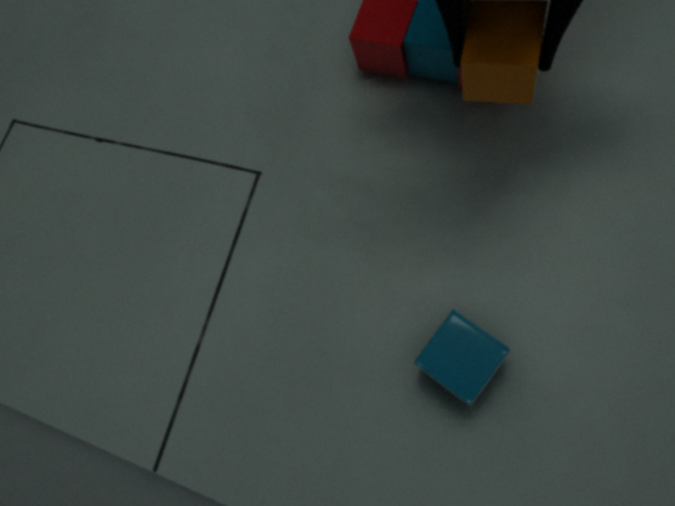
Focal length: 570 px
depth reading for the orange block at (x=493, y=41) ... 30.4cm.
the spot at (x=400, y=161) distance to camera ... 41.6cm.
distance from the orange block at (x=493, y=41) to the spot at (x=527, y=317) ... 16.9cm.
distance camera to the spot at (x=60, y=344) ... 43.8cm.
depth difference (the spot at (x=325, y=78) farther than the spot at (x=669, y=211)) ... 8.6cm.
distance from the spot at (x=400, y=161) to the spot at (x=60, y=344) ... 29.2cm.
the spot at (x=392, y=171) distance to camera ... 41.5cm.
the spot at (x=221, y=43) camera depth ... 48.3cm.
